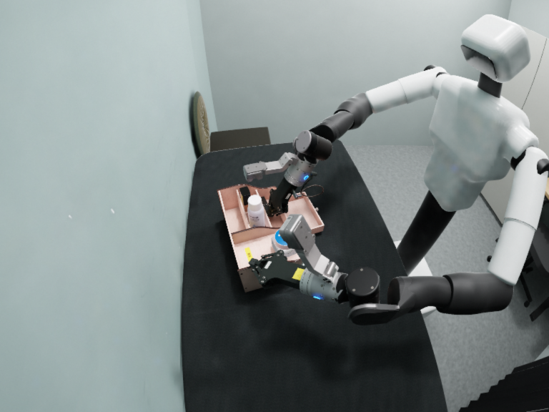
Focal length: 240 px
In terms of distance to the camera, between pixel <429, 261> and pixel <172, 336> the larger belongs to pixel <429, 261>.
Going straight from pixel <276, 15> to pixel <429, 261> covers 213.3 centimeters.
Ranking pixel <171, 198> and pixel <46, 260> by depth, the farther comes out as pixel <171, 198>.
The estimated depth of pixel <276, 15> from the camera is 135.8 centimeters.
The real-world distance between pixel <496, 121> and pixel <67, 373> is approximately 85.6 centimeters.
From the camera's viewpoint, the closer of pixel <496, 121> and pixel <67, 373> is pixel <67, 373>.
As the crow flies, pixel <171, 198> to pixel <46, 260> is 52.6 centimeters.
